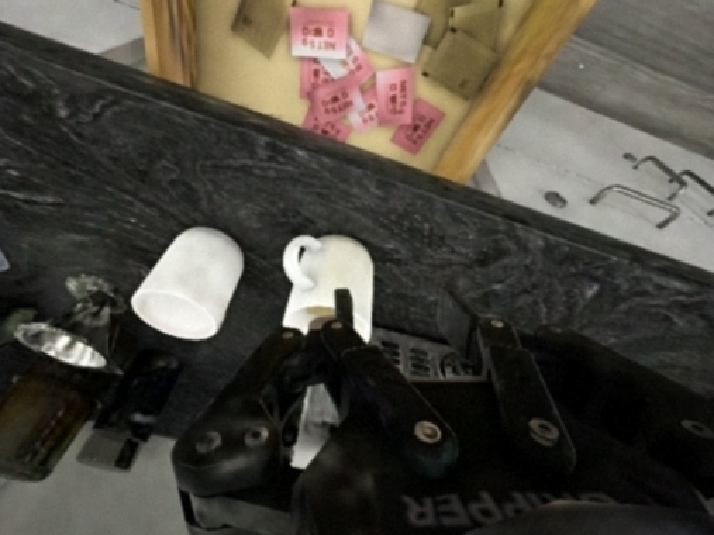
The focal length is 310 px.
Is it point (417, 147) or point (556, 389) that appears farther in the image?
point (417, 147)

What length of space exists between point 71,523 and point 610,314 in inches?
32.85

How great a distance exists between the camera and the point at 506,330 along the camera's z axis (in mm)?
120

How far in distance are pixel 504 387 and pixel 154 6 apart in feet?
1.18

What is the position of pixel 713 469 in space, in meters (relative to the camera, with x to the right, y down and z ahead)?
(0.078, 0.045, 0.075)

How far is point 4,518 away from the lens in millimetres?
435

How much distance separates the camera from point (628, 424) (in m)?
0.10

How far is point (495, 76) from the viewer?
0.33 m

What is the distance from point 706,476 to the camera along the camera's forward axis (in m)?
0.08

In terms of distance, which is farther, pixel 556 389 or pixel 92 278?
pixel 92 278

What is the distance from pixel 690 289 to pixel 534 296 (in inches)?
5.35

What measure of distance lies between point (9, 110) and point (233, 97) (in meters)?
0.20

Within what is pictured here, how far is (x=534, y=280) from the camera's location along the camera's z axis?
1.100 feet

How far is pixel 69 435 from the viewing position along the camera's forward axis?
0.39 metres

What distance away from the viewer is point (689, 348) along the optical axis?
1.312 ft

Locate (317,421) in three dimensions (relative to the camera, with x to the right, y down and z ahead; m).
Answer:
(-0.041, 0.151, 0.298)

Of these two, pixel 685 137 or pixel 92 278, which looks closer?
pixel 92 278
